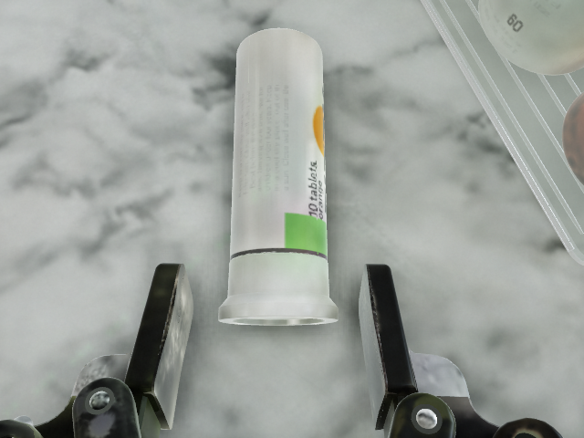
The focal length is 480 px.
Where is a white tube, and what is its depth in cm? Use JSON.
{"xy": [264, 203], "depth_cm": 13.3}
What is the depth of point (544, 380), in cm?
15.8
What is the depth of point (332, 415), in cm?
14.9
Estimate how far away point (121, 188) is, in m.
0.161
